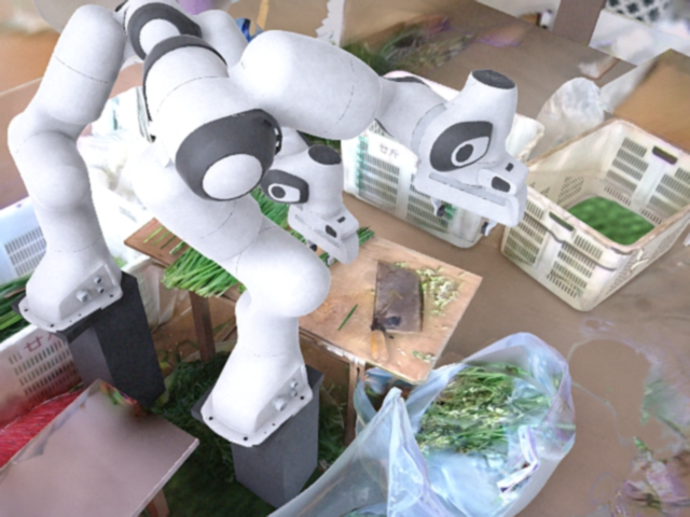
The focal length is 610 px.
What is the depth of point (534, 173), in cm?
215.5
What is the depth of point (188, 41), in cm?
70.9
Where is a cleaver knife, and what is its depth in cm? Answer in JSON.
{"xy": [402, 299], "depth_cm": 140.3}
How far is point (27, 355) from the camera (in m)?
1.54
